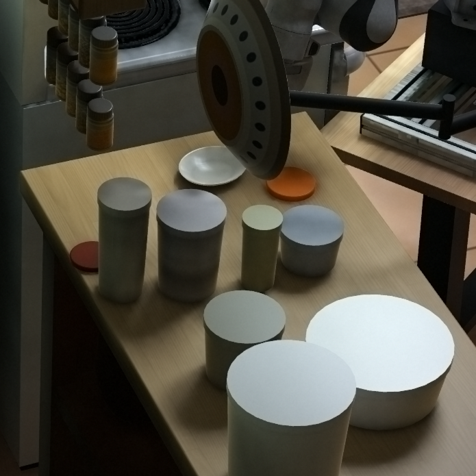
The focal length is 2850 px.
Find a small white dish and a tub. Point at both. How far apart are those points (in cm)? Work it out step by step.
Small white dish: pixel (211, 164), depth ≈ 475.1 cm
Tub: pixel (194, 253), depth ≈ 440.7 cm
Difference across the image ≈ 15.5 cm
Depth difference = 475.1 - 440.7 = 34.4 cm
Distance = √(difference across the image² + depth difference²) = √(15.5² + 34.4²) = 37.7 cm
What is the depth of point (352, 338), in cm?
428.3
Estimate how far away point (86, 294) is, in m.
4.510
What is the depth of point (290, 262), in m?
4.531
